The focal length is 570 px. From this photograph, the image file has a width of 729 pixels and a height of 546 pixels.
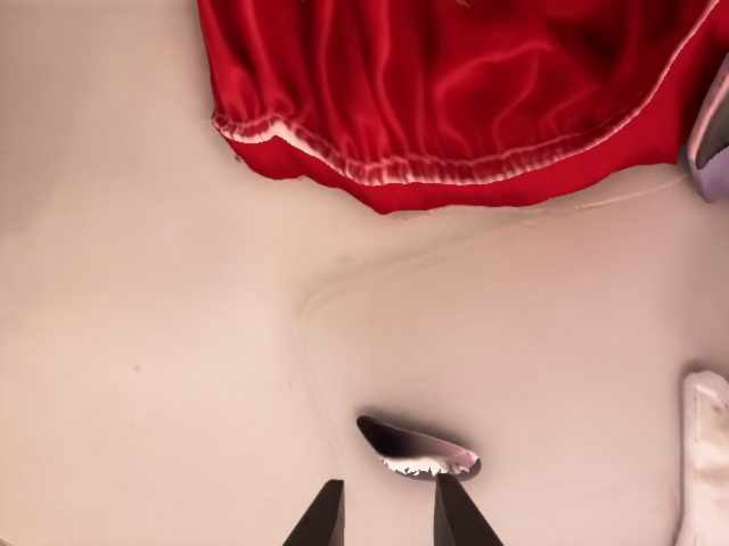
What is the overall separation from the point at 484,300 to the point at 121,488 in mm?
149

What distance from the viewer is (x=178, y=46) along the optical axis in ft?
0.65

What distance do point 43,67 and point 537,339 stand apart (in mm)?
196

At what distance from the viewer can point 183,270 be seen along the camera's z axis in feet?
0.67

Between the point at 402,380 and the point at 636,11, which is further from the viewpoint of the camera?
the point at 402,380

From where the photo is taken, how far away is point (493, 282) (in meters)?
0.20

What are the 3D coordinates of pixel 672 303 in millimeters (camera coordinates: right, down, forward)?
(106, 10, 197)

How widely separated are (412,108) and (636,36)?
7.1cm

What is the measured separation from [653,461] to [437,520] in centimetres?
13.4

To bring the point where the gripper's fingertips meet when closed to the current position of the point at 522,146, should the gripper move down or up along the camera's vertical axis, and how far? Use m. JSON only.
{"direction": "up", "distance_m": 0.084}

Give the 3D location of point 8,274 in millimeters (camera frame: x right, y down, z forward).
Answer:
(-128, 1, 207)

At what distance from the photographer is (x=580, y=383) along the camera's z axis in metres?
0.20

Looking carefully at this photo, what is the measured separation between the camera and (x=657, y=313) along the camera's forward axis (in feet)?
0.65

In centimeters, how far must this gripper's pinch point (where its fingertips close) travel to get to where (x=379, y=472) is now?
10.0

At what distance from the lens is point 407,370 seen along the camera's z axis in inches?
7.99

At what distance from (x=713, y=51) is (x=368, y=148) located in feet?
0.34

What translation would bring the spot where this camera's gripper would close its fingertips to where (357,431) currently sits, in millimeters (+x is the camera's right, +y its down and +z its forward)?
(-7, 13, 95)

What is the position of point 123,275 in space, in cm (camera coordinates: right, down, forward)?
(-8.6, 0.1, 20.5)

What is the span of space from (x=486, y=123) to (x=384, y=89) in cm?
3.5

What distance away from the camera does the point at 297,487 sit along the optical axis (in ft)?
0.68

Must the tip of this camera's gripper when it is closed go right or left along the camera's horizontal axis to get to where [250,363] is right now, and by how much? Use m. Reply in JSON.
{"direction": "left", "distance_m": 0.046}

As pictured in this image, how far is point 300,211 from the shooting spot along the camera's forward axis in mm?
200

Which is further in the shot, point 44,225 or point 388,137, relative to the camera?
point 44,225

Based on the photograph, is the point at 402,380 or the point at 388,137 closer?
the point at 388,137

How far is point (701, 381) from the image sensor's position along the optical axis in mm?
193
